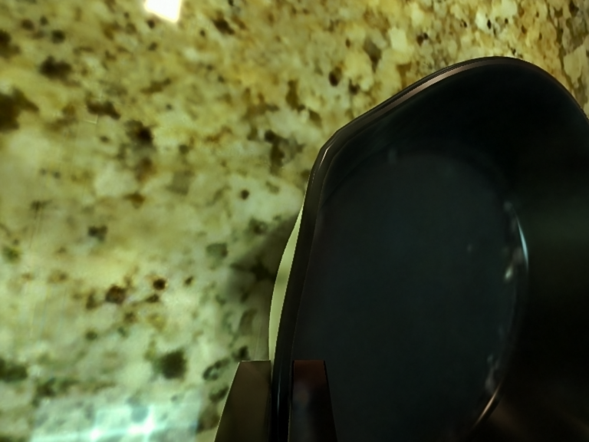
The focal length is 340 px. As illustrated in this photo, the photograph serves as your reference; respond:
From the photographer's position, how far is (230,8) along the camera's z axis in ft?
0.341

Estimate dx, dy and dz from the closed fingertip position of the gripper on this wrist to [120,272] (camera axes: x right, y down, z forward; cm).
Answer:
(-4.6, -2.6, 1.9)

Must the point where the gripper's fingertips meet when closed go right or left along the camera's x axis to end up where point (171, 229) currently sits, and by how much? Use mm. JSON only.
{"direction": "left", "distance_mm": 34}

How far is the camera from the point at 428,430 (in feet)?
0.426

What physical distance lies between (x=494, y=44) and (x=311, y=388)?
176 mm

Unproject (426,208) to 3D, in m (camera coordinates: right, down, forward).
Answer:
(0.047, -0.005, 0.121)

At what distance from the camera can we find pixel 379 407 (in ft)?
0.380

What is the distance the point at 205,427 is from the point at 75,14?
0.122 meters

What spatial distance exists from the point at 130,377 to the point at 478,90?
0.128m

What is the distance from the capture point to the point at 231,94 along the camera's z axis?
105 millimetres

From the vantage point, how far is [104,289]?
0.092 meters

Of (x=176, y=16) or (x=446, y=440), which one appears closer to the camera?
(x=176, y=16)

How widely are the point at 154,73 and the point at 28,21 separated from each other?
0.096 feet

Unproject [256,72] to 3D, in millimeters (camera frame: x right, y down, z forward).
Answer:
(-12, -48, 108)

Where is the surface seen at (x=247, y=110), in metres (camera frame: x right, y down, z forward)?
(-0.015, -0.035, 0.108)

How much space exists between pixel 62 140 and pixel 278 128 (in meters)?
0.061

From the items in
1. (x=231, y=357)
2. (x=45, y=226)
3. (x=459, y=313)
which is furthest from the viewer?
(x=459, y=313)

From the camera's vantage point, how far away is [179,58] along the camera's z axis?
3.86 inches

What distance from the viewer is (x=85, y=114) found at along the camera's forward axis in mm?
88

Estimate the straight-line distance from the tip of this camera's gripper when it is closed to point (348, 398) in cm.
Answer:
4.3

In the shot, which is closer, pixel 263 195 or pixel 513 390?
pixel 263 195

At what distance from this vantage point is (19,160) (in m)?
0.083

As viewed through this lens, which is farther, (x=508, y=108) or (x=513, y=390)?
(x=513, y=390)

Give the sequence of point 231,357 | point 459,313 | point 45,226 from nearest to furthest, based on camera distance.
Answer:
point 45,226 < point 231,357 < point 459,313

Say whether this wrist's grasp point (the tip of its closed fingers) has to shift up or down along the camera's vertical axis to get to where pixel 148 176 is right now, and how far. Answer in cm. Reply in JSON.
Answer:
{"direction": "up", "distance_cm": 5.3}

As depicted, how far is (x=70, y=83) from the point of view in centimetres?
8.7

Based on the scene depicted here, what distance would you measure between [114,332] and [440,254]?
0.112m
